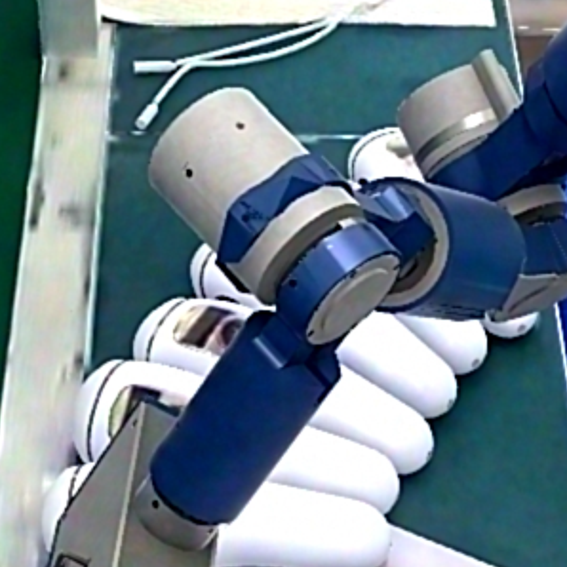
(1) does the point at (484, 174) exceed 1.4 m in distance from the camera
Solution: no
(2) How far does the white cord at (198, 61) sit from the point at (484, 174) in m?
Solution: 0.51 m
(3) how far away is the white cord at (198, 61) from the camera in this shot
(Unit: m)
Solution: 1.50 m
(4) Next, the distance between the point at (375, 139) and the point at (328, 82). (Unit: m)
Solution: 0.14 m
